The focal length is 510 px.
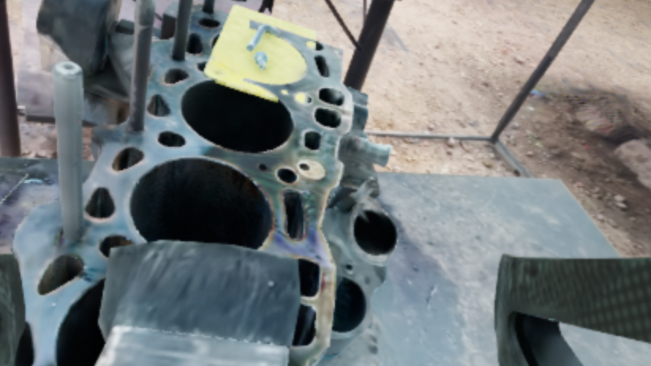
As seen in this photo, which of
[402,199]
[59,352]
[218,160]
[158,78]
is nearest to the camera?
[59,352]

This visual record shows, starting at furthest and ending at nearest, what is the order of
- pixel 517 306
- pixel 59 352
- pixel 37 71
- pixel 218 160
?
1. pixel 37 71
2. pixel 218 160
3. pixel 59 352
4. pixel 517 306

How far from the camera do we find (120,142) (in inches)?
11.21

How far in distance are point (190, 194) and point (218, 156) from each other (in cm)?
3.4

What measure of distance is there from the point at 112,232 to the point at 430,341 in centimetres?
41.6

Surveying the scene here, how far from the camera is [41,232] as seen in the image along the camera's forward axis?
0.750ft

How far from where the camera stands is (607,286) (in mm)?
62

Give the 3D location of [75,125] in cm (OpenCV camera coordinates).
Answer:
(-9.4, -2.2, 18.7)

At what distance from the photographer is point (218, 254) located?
23.9 cm

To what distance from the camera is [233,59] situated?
15.00 inches

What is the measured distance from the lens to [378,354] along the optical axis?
0.529 metres

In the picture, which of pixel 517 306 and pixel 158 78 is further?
pixel 158 78

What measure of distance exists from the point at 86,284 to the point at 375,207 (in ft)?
0.713

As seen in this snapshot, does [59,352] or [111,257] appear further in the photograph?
[111,257]

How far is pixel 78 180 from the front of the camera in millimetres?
207

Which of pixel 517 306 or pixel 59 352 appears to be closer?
pixel 517 306

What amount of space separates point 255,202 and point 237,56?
138 mm

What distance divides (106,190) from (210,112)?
0.133 metres

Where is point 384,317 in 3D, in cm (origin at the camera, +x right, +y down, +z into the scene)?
(6.4, 14.9, 56.6)

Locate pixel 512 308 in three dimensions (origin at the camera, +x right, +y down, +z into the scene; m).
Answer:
(0.030, 0.020, 0.084)

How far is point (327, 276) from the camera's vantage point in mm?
265

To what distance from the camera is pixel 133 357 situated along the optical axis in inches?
7.27
